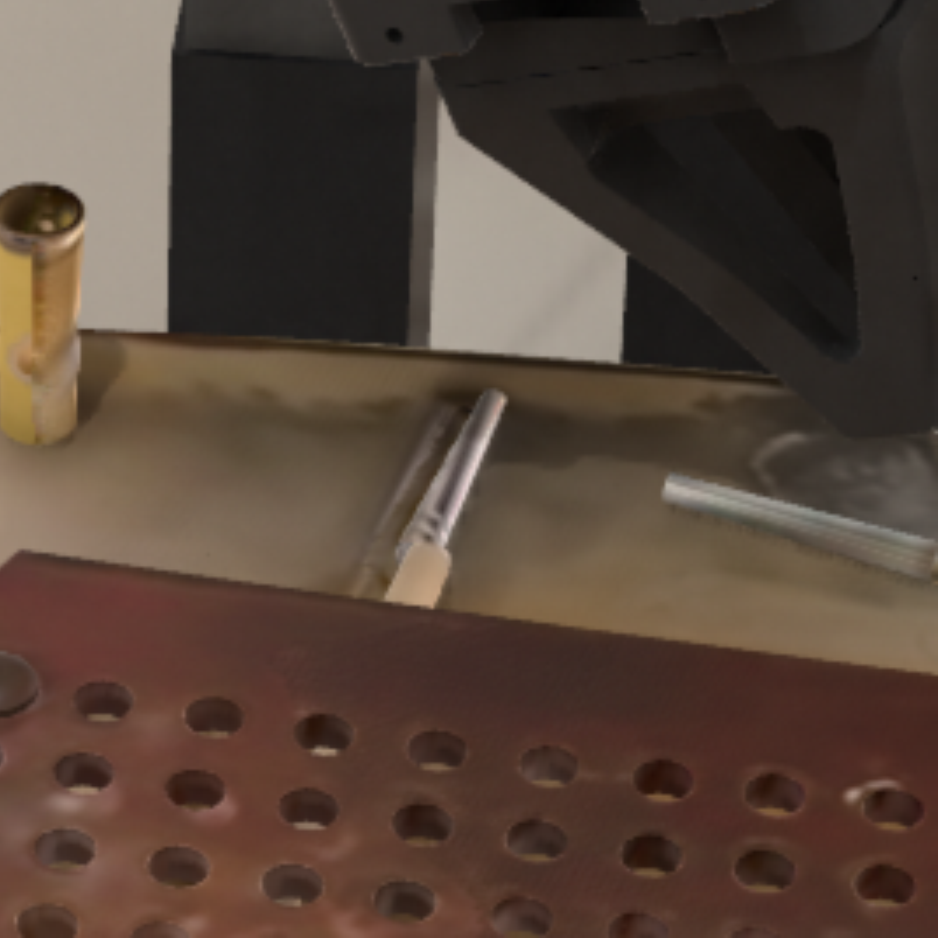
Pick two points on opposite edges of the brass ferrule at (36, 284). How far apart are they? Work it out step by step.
Real span ≈ 3.9 cm
Opposite edges: (36, 182), (36, 444)
Apparent span = 444 − 182 = 262 px
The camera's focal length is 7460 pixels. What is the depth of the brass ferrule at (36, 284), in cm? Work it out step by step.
Distance = focal length × real span / apparent span = 7460 × 3.9 / 262 = 111.0 cm
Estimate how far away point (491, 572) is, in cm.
103.6
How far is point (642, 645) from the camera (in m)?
0.929
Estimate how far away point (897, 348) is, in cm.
99.9
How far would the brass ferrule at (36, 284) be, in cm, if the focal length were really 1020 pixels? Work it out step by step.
Distance = focal length × real span / apparent span = 1020 × 3.9 / 262 = 15.2 cm
